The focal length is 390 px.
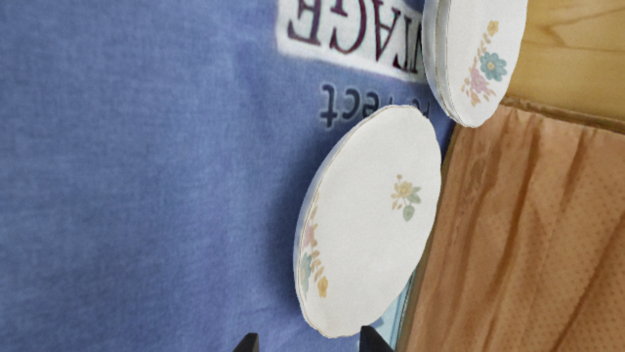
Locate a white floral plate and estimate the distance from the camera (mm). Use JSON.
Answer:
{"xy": [348, 277], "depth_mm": 203}

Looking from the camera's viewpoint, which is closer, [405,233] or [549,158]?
[405,233]

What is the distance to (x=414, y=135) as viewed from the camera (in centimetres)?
20.0

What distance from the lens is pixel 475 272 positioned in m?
0.329

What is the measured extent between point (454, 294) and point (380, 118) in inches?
8.53

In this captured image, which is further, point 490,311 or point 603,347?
point 490,311

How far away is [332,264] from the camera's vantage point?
192 millimetres

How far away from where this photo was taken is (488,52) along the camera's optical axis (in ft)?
0.812

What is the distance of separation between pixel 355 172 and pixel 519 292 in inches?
8.92

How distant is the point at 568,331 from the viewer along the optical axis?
304 mm

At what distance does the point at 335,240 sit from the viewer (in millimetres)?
189

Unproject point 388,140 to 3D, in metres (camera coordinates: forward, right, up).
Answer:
(0.194, 0.038, 0.018)

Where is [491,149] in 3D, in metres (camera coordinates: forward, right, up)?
(0.302, 0.139, 0.021)

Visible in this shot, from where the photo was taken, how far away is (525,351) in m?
0.326

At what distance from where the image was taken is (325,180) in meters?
0.169

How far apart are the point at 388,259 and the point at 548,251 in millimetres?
167

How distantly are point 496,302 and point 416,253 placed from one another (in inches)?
6.19

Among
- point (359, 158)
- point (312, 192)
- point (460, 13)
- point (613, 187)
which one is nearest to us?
point (312, 192)
